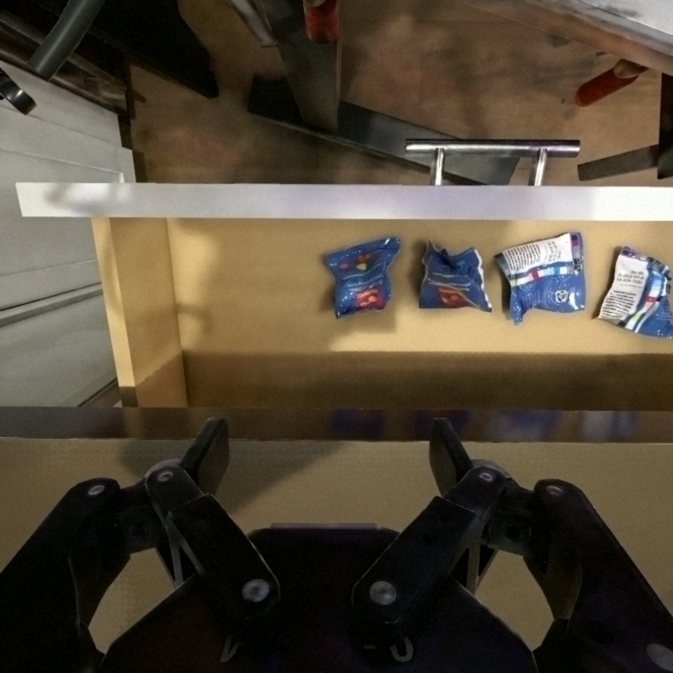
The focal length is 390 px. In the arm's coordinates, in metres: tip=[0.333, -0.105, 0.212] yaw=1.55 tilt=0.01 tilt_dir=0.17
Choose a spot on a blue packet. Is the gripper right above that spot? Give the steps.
Blue packet: at (647, 309)
Spot straight below the gripper: (332, 315)
Error right in the picture ≈ 0.281 m
Error up in the picture ≈ 0.012 m
Picture right, in the arm's axes = (cos(yaw), sin(yaw)) = (cos(1.55), sin(1.55)) = (0.021, 1.000)
Picture up, in the arm's axes = (-sin(yaw), cos(yaw)) = (-1.000, 0.021)
Move = error right × picture right + error up × picture up = 0.281 × (0.021, 1.000) + 0.012 × (-1.000, 0.021) = (-0.006, 0.281) m
New position = tip + move = (0.333, -0.105) + (-0.006, 0.281) = (0.327, 0.176) m
Distance to move = √((-0.006)² + 0.281²) = 0.281 m
Lined up (within 0.02 m)? 0.281 ≥ 0.02, so no
